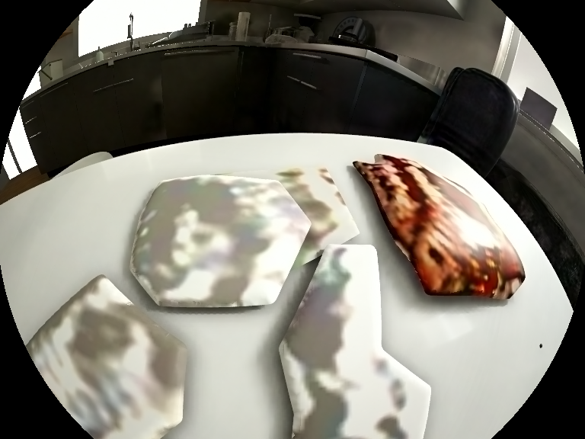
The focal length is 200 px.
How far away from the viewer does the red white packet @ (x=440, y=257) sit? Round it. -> about 0.09 meters
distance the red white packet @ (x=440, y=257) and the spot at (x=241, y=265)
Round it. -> about 0.10 meters
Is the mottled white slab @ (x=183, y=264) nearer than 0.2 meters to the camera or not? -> yes
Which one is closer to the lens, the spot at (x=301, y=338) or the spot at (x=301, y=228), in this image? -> the spot at (x=301, y=338)
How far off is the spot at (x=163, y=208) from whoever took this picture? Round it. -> about 0.09 meters
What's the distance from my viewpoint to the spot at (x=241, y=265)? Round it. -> about 0.08 meters
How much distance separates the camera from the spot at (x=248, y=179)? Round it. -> about 0.12 meters
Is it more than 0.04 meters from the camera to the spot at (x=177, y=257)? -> yes
